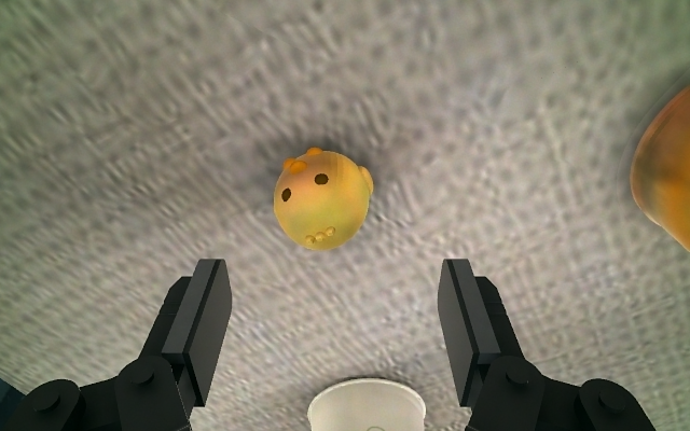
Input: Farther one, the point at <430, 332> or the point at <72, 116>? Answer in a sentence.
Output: The point at <430, 332> sits farther back.
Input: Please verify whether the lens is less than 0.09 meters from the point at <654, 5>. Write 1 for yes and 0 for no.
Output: 0
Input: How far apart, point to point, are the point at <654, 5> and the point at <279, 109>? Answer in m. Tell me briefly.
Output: Close to 0.127 meters.
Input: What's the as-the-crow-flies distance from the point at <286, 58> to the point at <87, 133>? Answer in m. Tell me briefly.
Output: Looks like 0.079 meters.
